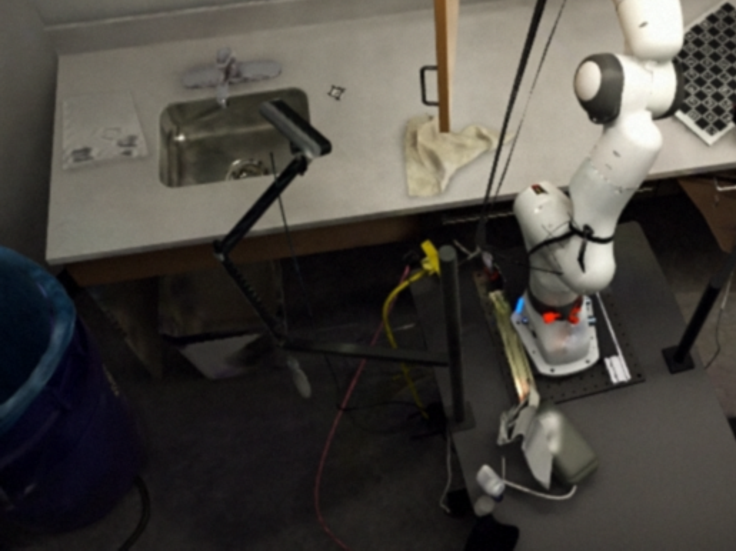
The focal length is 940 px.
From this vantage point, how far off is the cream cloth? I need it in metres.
Approximately 2.27 metres

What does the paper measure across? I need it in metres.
Approximately 0.19 metres

